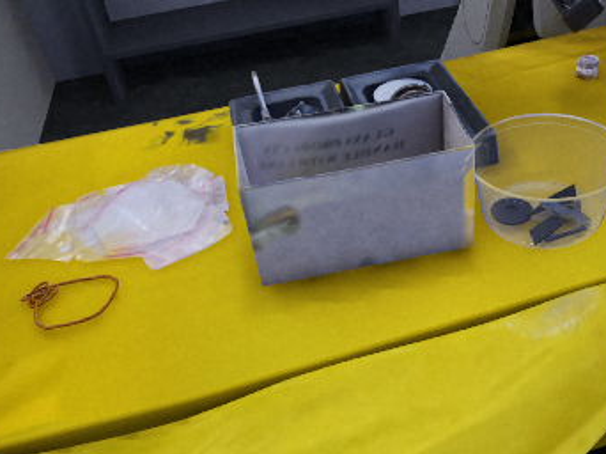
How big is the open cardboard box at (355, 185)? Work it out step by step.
True size ≈ 18.6 cm
Edges: (242, 207), (474, 163)
Size in pixels = √((474 - 242)² + (207 - 163)²) = 236 px
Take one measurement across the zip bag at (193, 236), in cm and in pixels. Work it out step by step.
True size ≈ 9.0 cm
Edges: (145, 263), (228, 217)
Size in pixels = √((228 - 145)² + (263 - 217)²) = 95 px
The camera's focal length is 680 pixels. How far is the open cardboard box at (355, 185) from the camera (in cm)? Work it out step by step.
Depth = focal length × true size / size in pixels = 680 × 18.6 / 236 = 53.6 cm
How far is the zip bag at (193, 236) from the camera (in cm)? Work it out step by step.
Depth = focal length × true size / size in pixels = 680 × 9.0 / 95 = 64.4 cm
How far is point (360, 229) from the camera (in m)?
0.563
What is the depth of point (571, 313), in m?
0.545
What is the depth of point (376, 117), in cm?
60.8
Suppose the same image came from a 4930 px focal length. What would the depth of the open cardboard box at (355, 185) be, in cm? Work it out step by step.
Depth = focal length × true size / size in pixels = 4930 × 18.6 / 236 = 388.6 cm
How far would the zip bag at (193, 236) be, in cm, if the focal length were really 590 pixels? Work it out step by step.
Depth = focal length × true size / size in pixels = 590 × 9.0 / 95 = 55.9 cm
